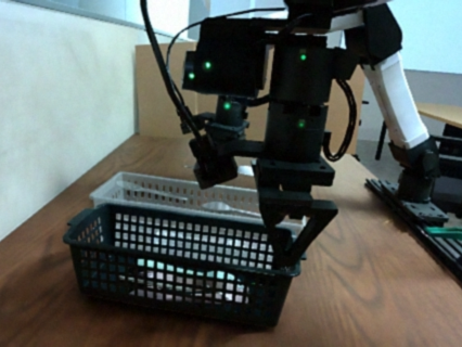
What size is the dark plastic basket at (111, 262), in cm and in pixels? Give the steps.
True span ≈ 27.3 cm
Edge pixels: (62, 241), (291, 279)
Span in pixels = √((291 − 62)² + (279 − 241)²) = 232 px
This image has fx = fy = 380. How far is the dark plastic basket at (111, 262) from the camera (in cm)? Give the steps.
Depth = focal length × true span / span in pixels = 380 × 27.3 / 232 = 44.7 cm
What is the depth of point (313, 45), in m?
0.328
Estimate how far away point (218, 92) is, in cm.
36.5
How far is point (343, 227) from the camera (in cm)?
76.6
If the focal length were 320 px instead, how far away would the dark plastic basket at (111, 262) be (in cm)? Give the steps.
Depth = focal length × true span / span in pixels = 320 × 27.3 / 232 = 37.7 cm
